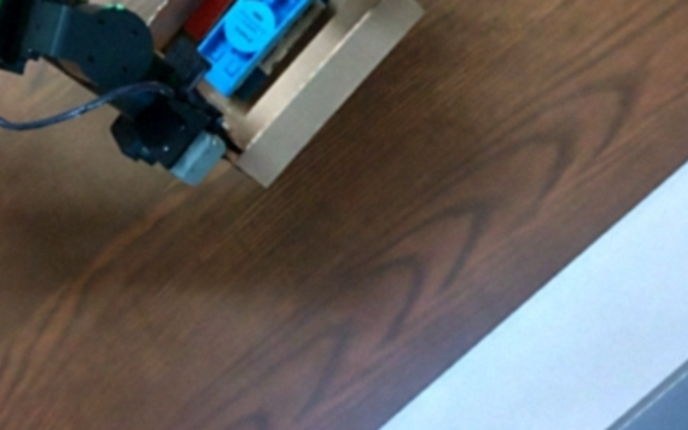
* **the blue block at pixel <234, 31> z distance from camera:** 0.899 meters
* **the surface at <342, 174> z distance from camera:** 0.971 meters
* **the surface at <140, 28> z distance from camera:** 0.619 meters
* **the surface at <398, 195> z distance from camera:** 0.972 meters
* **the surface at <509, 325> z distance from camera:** 0.958 meters
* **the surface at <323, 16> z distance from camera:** 0.951 meters
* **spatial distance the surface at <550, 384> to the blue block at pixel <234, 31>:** 0.451 meters
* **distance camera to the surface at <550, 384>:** 0.747 meters
